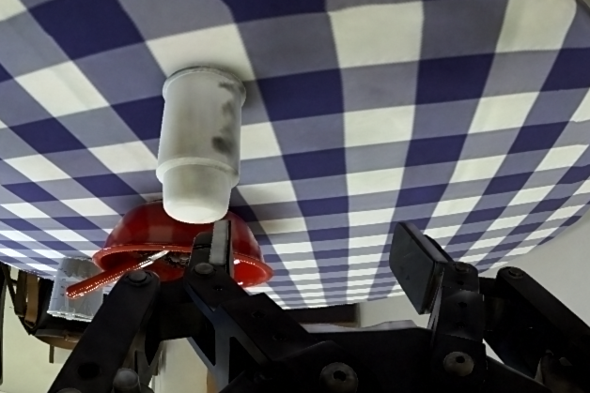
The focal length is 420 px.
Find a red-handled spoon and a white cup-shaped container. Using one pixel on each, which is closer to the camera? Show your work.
Red-handled spoon: pixel (112, 273), depth ≈ 36.9 cm
White cup-shaped container: pixel (209, 117), depth ≈ 19.0 cm
Comparison: 19.0 < 36.9
Closer: white cup-shaped container
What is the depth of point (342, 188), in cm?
32.9
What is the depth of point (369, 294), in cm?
75.8
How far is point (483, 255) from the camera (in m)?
0.536
